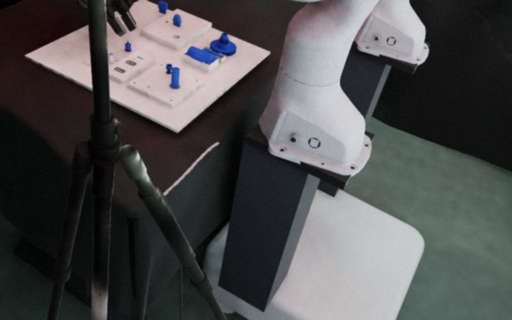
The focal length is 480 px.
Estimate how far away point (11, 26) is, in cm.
107.7
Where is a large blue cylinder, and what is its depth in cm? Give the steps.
Position in the image: (203, 56)
Opposite edges: (188, 50), (213, 61)
Span in the image = √((213 − 188)² + (61 − 50)²) = 27 px
Physical span ≈ 6.2 cm
Distance from the camera = focal length × physical span / span in the image = 480 × 6.2 / 27 = 110.2 cm
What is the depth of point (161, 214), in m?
0.707
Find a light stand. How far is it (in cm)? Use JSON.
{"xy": [102, 142], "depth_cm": 59.5}
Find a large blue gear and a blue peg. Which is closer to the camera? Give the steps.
Large blue gear: pixel (216, 48), depth ≈ 111.5 cm
Blue peg: pixel (177, 78), depth ≈ 96.1 cm
Comparison: 96.1 < 111.5
Answer: blue peg
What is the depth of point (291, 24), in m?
0.795
